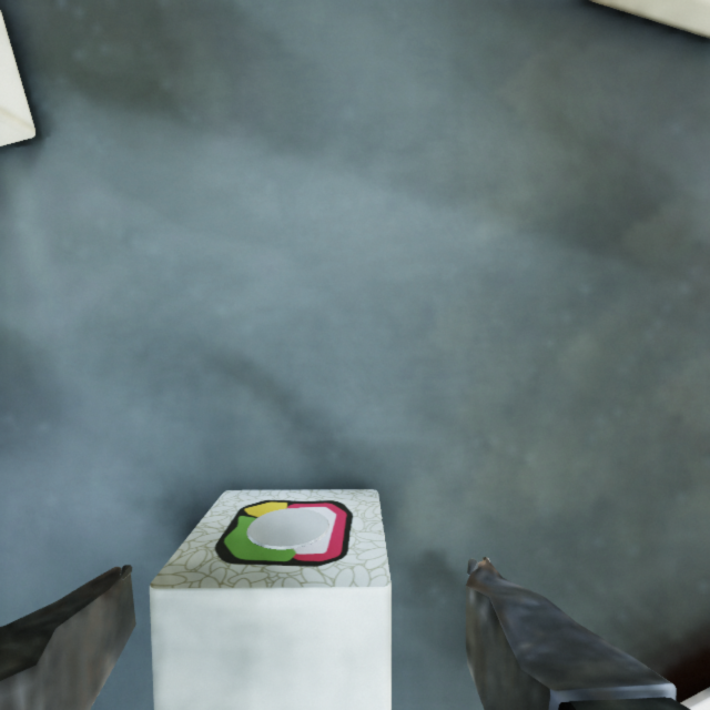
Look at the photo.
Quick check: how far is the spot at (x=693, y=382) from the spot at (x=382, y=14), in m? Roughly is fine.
0.11m
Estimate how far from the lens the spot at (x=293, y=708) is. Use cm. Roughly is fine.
6cm
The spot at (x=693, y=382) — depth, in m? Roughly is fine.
0.10m
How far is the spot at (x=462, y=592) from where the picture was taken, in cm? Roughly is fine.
10cm
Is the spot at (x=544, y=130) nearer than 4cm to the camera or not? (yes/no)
no
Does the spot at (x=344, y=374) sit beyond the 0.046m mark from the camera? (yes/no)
yes
